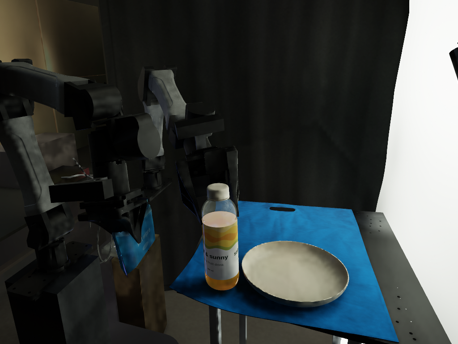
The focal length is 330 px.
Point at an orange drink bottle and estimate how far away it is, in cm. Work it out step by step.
Location: (215, 251)
Edge pixels: (203, 245), (237, 243)
Size in the image = √((237 − 203)² + (245 − 243)²) = 34 px
True size ≈ 6.4 cm
Depth = focal length × true size ÷ size in the image = 330 × 6.4 ÷ 34 = 62.1 cm
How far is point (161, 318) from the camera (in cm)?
147.7
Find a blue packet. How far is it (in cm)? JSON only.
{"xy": [133, 252], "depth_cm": 58.1}
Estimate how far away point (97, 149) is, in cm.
53.3
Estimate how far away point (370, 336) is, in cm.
51.6
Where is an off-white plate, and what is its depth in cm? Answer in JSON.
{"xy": [306, 263], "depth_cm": 70.4}
